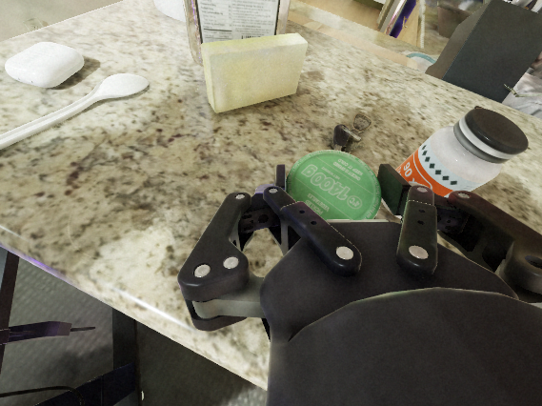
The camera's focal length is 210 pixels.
> Along the viewing direction, how far away is the white spoon at pixel (110, 86)?
224 millimetres
> What is the longest dimension of the yellow sponge at pixel (267, 62)?
117 millimetres
> What's the spatial distance between the white spoon at pixel (110, 86) and the knife block at pixel (494, 35)?
625 millimetres
> Estimate depth: the knife block at pixel (494, 35).
400 millimetres
